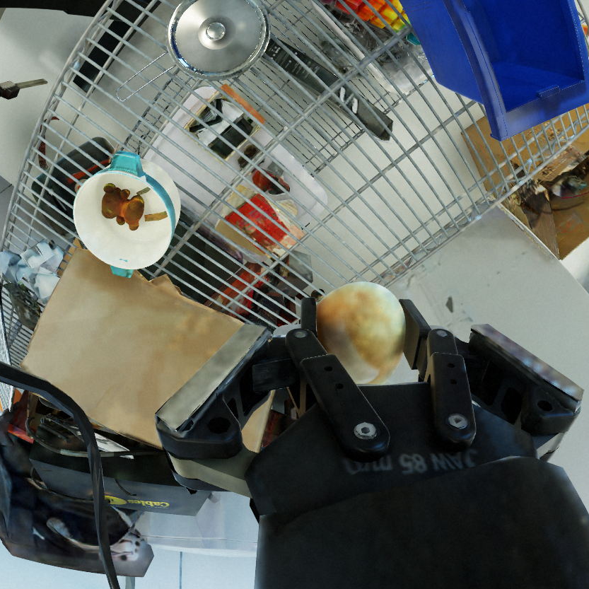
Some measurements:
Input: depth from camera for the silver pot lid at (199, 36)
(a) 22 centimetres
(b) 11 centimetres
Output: (a) 22 centimetres
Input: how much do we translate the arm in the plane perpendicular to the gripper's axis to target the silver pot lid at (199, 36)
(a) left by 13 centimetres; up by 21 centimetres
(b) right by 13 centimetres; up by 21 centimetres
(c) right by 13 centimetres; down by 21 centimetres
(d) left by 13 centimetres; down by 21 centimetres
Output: (a) left by 13 centimetres; up by 21 centimetres
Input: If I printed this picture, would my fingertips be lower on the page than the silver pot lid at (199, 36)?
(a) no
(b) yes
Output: (b) yes
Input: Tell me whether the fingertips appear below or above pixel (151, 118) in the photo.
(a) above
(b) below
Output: (b) below
